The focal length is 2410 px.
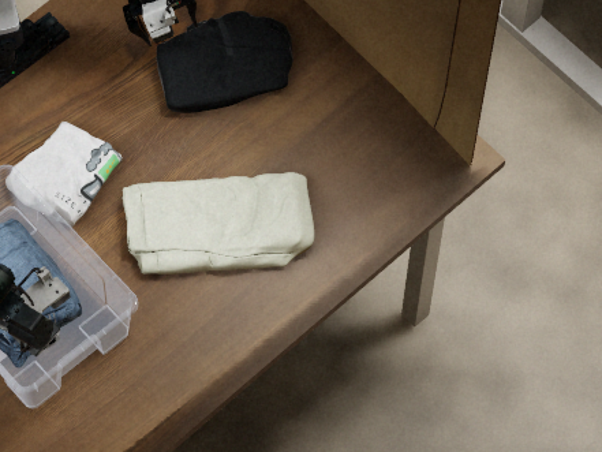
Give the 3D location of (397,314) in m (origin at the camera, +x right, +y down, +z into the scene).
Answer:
(0.212, 0.194, 5.259)

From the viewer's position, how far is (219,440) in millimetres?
5122

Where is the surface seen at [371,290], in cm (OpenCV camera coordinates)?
(15.6, 14.1, 528.4)

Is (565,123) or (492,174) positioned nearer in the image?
(492,174)

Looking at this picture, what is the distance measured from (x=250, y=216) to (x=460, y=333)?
89.8cm

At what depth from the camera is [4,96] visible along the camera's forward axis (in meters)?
4.637

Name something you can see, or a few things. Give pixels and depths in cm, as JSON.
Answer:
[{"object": "folded cream trousers", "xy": [232, 236], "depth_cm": 447.8}, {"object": "folded black cloth", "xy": [225, 78], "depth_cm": 461.5}]

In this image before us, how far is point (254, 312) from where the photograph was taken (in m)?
4.445

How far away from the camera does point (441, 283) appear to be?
208.45 inches

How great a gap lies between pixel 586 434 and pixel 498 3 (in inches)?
54.70

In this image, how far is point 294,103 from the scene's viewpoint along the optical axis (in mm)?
4642

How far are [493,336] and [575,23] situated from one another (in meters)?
0.820

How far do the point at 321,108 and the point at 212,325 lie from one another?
0.501 meters

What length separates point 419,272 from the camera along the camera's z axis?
5009 millimetres

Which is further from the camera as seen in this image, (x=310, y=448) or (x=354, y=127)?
(x=310, y=448)

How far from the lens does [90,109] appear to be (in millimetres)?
4627

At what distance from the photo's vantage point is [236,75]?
4617mm

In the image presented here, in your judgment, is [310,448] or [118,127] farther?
[310,448]
